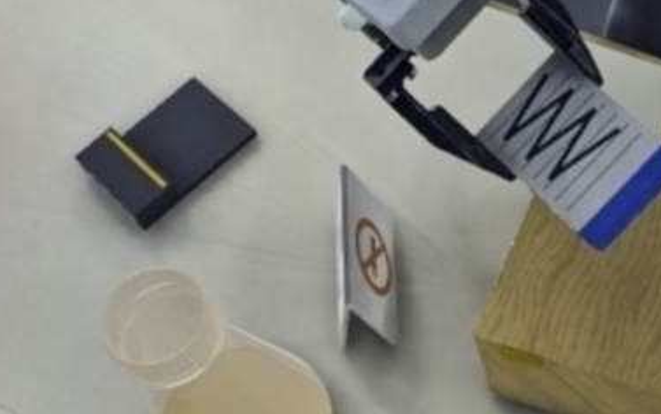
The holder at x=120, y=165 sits 819 mm from the camera.
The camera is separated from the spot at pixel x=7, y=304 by 809 mm.
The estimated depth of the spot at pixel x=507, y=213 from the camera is 758 mm.
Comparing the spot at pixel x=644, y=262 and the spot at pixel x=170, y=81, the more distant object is the spot at pixel x=170, y=81.
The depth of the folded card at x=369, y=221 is 736 mm.
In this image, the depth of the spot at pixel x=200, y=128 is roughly 838 mm.
